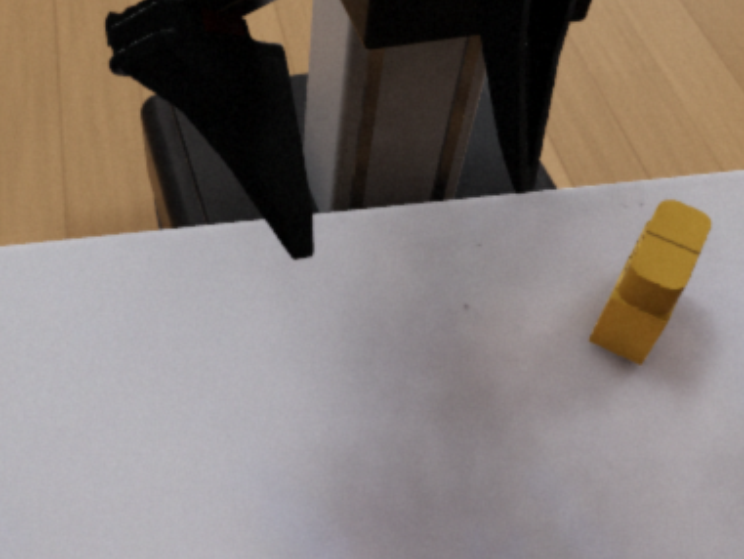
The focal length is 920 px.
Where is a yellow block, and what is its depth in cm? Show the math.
Pixel: (647, 282)
Edge pixels: (616, 353), (690, 205)
Apparent size = sqrt((690 - 616)**2 + (353 - 205)**2) = 165 px
Real size ~ 8.3 cm
Depth = focal length * real size / apparent size = 920 * 8.3 / 165 = 46.3 cm
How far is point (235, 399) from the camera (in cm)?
44.7
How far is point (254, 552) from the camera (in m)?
0.402
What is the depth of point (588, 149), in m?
1.684
